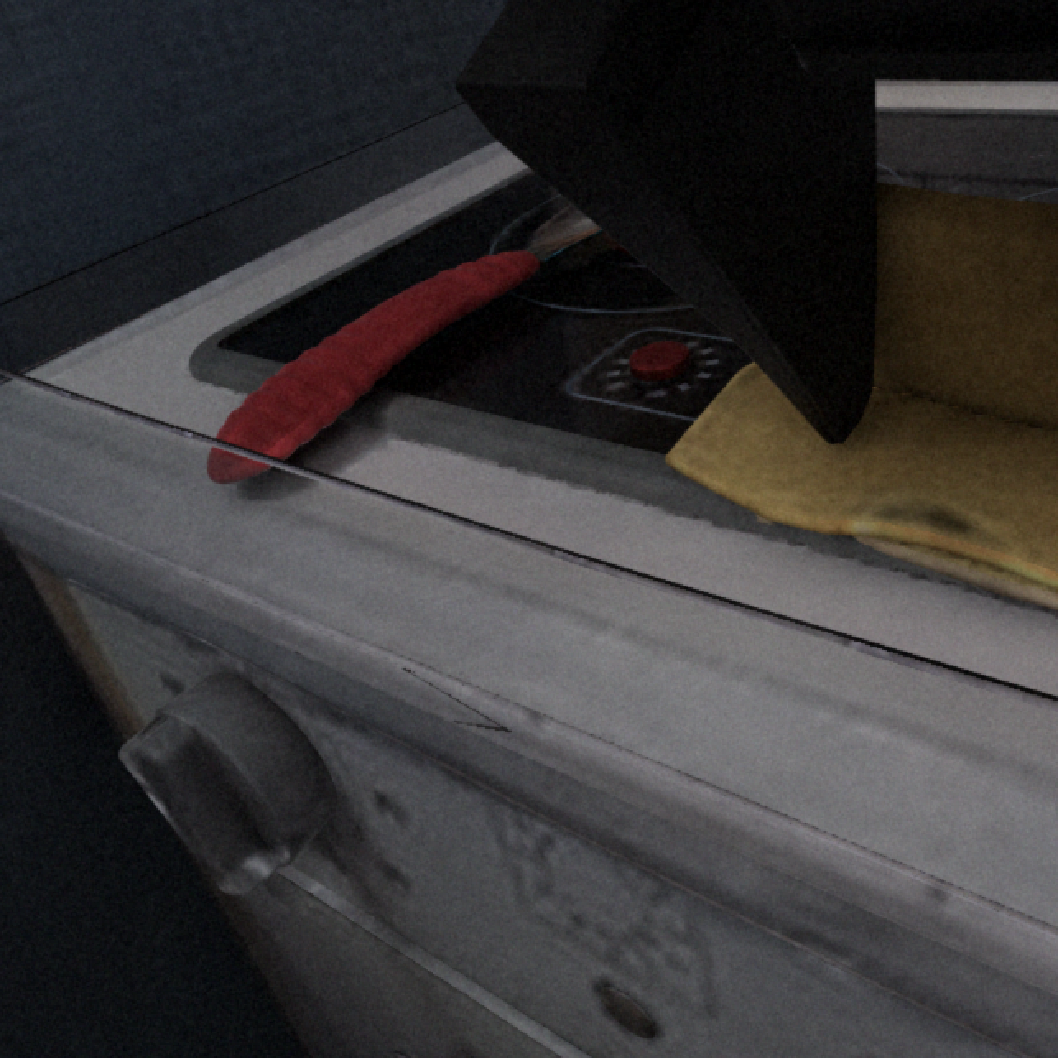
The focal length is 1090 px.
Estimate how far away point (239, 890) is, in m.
0.219
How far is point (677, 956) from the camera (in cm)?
17.6
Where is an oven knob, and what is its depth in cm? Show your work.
Location: (224, 744)
Edges: (174, 698), (296, 855)
Span in pixels = √((296 − 174)² + (855 − 698)²) = 199 px
True span ≈ 4.0 cm
Depth = focal length × true span ÷ span in pixels = 1090 × 4.0 ÷ 199 = 21.9 cm
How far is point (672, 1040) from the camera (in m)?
0.194
